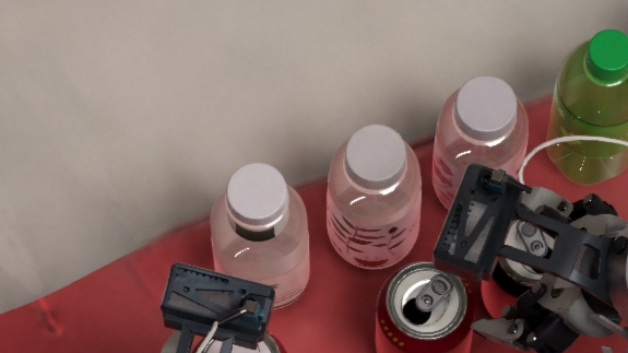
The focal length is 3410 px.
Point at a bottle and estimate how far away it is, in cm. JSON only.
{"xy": [358, 211], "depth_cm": 232.2}
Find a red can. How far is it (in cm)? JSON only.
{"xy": [437, 319], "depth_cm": 232.2}
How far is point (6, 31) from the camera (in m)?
2.51
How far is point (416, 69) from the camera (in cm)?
249.4
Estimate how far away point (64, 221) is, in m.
2.47
